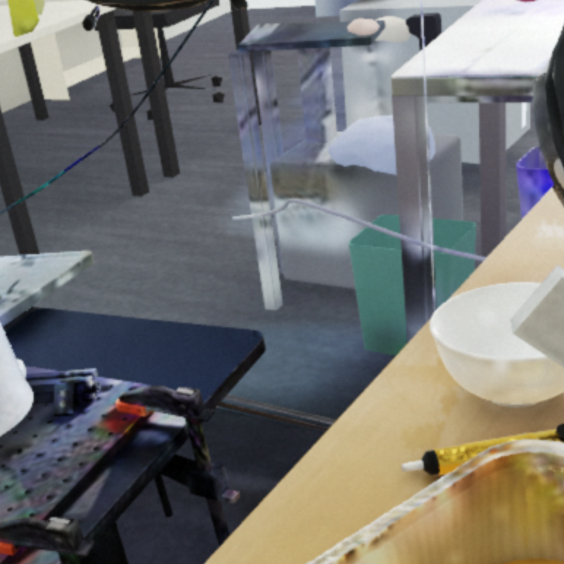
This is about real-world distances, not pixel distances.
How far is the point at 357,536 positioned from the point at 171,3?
311 mm

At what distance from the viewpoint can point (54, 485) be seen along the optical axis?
832 millimetres

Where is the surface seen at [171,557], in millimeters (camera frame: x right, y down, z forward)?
(-216, 544, 1820)

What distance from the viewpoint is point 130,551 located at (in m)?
1.848

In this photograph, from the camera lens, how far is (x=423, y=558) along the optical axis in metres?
0.564

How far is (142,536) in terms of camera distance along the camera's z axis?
188.6 cm

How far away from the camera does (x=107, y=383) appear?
985 millimetres

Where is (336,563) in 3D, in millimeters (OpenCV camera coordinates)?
(31, 159, 529)

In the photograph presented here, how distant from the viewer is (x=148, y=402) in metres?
0.915

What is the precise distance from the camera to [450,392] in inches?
30.95

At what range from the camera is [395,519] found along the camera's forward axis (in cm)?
55.6

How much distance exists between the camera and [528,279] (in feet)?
3.114

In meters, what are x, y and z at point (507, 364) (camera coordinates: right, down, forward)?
(0.160, 0.060, 0.698)
